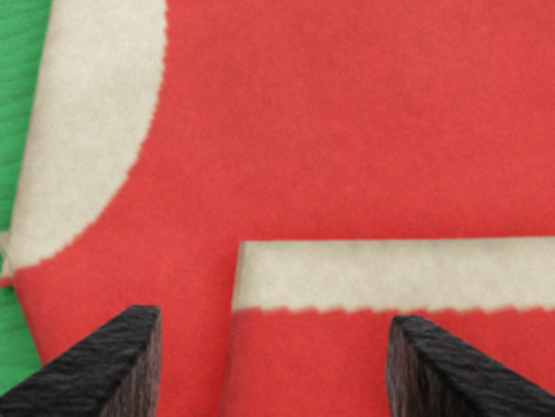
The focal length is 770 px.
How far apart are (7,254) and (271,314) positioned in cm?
5.0

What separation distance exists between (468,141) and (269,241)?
0.05 m

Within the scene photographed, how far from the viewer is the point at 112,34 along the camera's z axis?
16.9 centimetres

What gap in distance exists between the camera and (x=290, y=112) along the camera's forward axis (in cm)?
16.1

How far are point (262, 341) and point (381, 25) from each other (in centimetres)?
8.2

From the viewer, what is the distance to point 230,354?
130 millimetres

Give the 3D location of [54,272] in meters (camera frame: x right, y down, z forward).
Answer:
(-0.041, 0.012, 0.139)

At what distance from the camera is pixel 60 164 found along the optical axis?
150 mm

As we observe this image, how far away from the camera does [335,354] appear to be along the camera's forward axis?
0.13 meters

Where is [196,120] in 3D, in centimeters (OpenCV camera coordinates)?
(-1.7, -1.8, 15.8)

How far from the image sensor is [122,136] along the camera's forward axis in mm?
155

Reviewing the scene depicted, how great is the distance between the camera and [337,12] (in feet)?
0.58

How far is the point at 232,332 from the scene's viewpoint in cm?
13.2

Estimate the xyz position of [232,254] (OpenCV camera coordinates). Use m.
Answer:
(-0.009, 0.009, 0.143)

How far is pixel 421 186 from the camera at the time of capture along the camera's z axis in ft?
0.51
